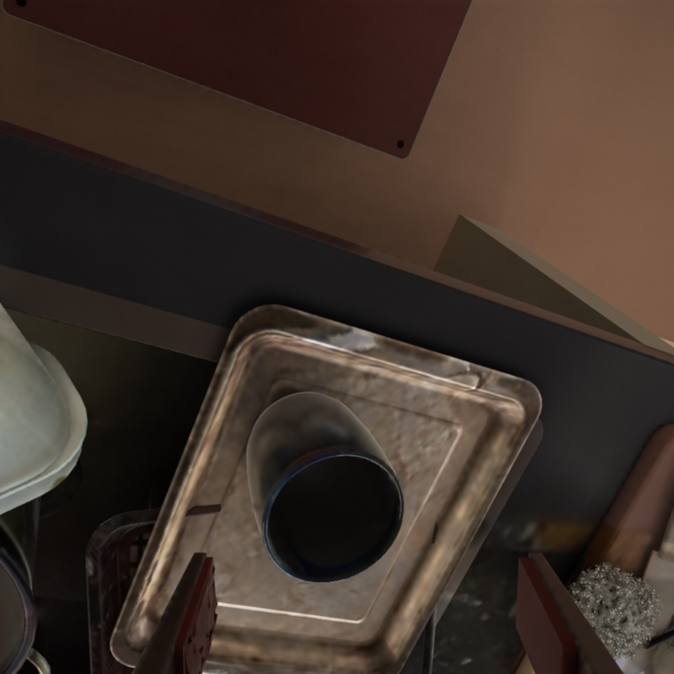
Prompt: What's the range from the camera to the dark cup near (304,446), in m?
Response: 0.383

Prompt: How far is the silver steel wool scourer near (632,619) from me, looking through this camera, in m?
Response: 0.542

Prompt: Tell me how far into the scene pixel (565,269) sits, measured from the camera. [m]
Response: 1.686

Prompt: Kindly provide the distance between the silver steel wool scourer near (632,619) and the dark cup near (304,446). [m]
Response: 0.311

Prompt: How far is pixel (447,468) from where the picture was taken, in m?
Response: 0.512

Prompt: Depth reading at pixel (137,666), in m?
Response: 0.162

